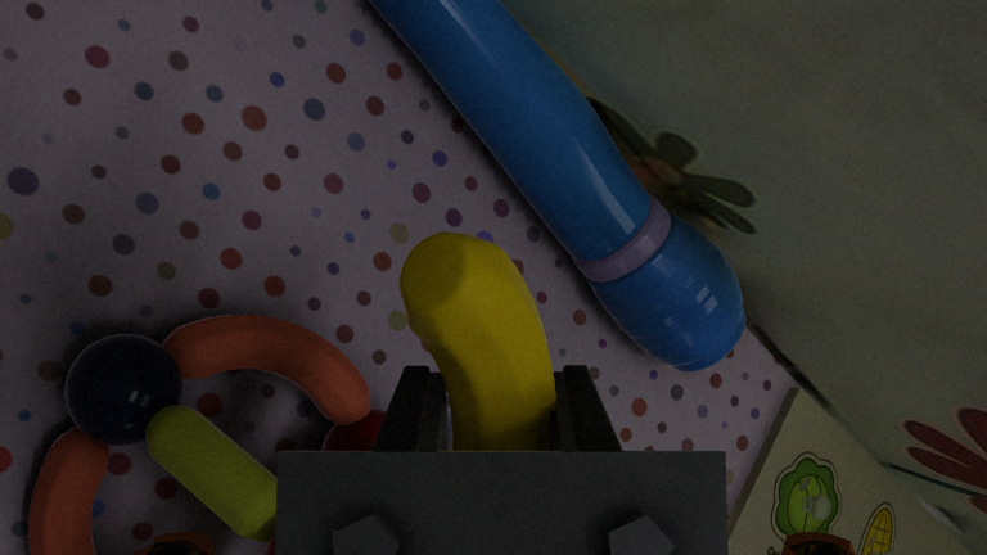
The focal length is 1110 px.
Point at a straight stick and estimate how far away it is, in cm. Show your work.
Location: (215, 479)
Opposite edges: (196, 495), (240, 446)
Size in the image = √((240 - 196)² + (495 - 446)²) = 66 px
Actual size ≈ 1.8 cm
Distance = focal length · actual size / size in the image = 1110 · 1.8 / 66 = 30.3 cm
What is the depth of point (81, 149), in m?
0.350
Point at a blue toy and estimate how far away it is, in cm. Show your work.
Location: (668, 296)
Opposite edges: (525, 197), (605, 128)
Size in the image = √((605 - 525)² + (197 - 128)²) = 106 px
Actual size ≈ 4.0 cm
Distance = focal length · actual size / size in the image = 1110 · 4.0 / 106 = 41.9 cm
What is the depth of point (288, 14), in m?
0.386
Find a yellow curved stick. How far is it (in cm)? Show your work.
Location: (480, 311)
Opposite edges: (434, 360), (542, 324)
Size in the image = √((542 - 434)² + (360 - 324)²) = 114 px
Actual size ≈ 1.8 cm
Distance = focal length · actual size / size in the image = 1110 · 1.8 / 114 = 17.5 cm
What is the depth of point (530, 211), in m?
0.451
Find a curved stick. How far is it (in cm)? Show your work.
Location: (215, 348)
Opposite edges: (171, 331), (369, 389)
Size in the image = √((369 - 171)² + (389 - 331)²) = 206 px
Actual size ≈ 7.1 cm
Distance = focal length · actual size / size in the image = 1110 · 7.1 / 206 = 38.3 cm
